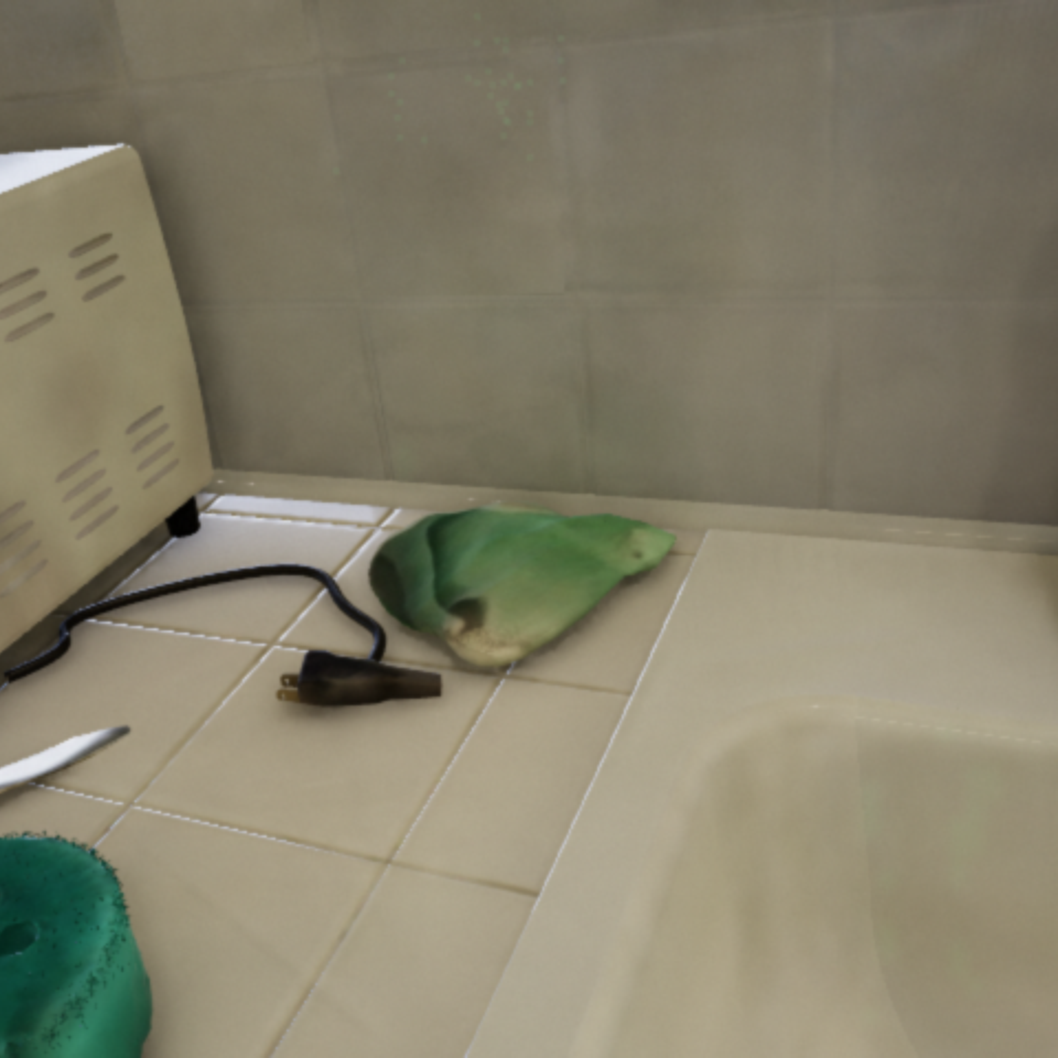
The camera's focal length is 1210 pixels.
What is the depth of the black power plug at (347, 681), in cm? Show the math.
True size ≈ 6.6 cm
Opposite edges: (282, 672), (440, 695)
Size in the image = √((440 - 282)² + (695 - 672)²) = 160 px
Depth = focal length × true size / size in the image = 1210 × 6.6 / 160 = 49.9 cm
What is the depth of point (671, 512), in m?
0.586
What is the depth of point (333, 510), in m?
0.658
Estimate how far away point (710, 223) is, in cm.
51.3
